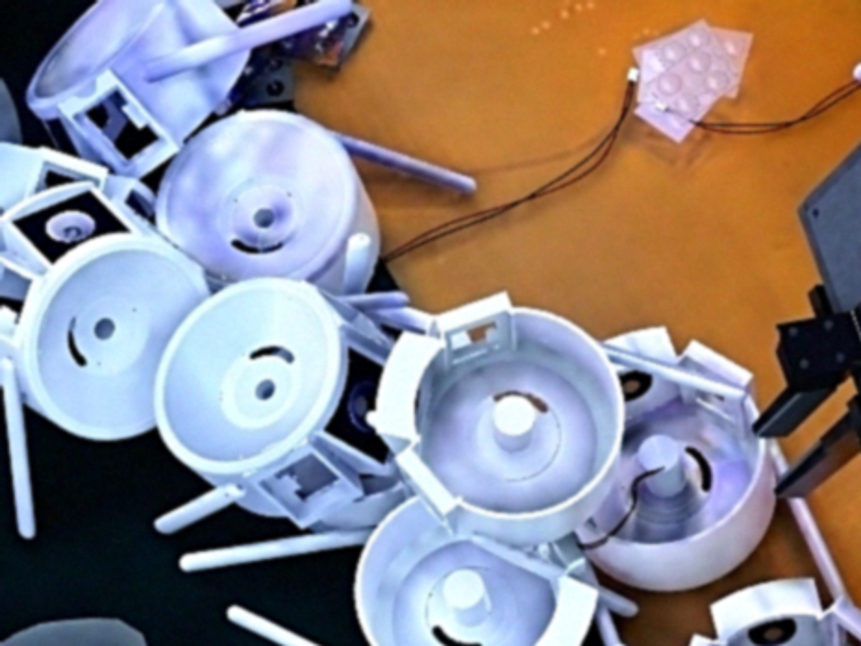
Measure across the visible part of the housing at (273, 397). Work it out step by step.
True size: about 10.8 cm
Opposite edges: (270, 277), (277, 516)
Apparent size = sqrt((277 - 270)^2 + (516 - 277)^2) = 239 px
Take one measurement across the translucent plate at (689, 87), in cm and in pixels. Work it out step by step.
True size: about 3.4 cm
Opposite edges: (664, 105), (722, 62)
Apparent size = sqrt((722 - 664)^2 + (105 - 62)^2) = 72 px
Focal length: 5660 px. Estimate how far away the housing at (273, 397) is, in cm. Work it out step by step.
Depth = focal length * true size / apparent size = 5660 * 10.8 / 239 = 255.8 cm
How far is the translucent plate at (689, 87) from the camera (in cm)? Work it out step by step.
Depth = focal length * true size / apparent size = 5660 * 3.4 / 72 = 267.3 cm
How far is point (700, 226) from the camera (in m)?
2.649
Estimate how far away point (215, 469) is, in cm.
251.9
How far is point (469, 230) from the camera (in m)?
2.663
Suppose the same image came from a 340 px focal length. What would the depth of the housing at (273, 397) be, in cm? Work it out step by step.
Depth = focal length * true size / apparent size = 340 * 10.8 / 239 = 15.4 cm
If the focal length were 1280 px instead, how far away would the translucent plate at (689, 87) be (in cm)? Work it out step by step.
Depth = focal length * true size / apparent size = 1280 * 3.4 / 72 = 60.4 cm
